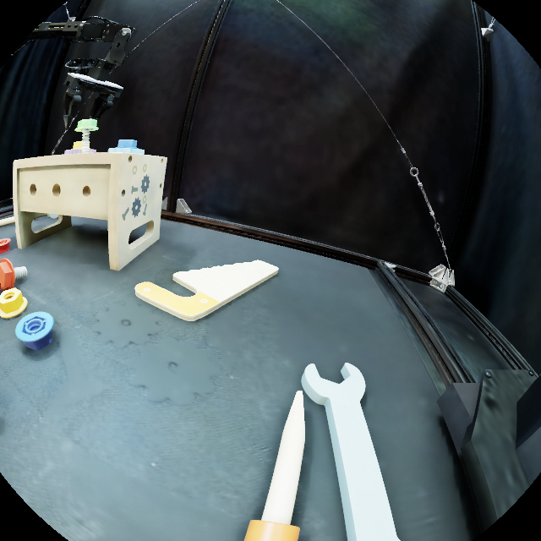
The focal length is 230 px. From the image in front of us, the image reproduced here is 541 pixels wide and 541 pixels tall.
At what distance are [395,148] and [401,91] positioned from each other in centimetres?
12.8

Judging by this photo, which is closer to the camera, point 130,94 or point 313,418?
point 313,418

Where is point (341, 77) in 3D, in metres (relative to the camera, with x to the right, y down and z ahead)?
(0.133, -0.364, 0.318)

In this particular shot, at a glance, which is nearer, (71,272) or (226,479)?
(226,479)

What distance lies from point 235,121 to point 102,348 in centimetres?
42.6

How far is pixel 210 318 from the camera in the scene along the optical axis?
19.1cm

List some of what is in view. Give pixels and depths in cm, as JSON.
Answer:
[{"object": "yellow round nut", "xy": [11, 305], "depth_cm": 10.5}, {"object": "toy saw", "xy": [237, 276], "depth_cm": 26.0}, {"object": "toy screwdriver", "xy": [280, 517], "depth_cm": 5.2}, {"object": "wooden toy bench", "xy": [124, 203], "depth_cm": 20.5}, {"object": "blue round nut", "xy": [31, 327], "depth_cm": 10.1}]

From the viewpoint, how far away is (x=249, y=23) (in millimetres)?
285

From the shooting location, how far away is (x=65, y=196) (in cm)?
18.3

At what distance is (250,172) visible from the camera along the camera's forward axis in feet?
1.354

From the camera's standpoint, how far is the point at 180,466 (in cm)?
7.6

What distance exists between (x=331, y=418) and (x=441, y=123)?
531mm

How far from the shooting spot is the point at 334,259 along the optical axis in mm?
423

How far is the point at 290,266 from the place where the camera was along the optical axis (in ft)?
1.123

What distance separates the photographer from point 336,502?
0.068 metres

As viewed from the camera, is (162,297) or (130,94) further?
(130,94)

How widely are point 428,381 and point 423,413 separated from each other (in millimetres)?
42

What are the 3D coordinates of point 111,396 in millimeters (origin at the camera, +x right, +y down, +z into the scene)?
(-91, 72, 97)
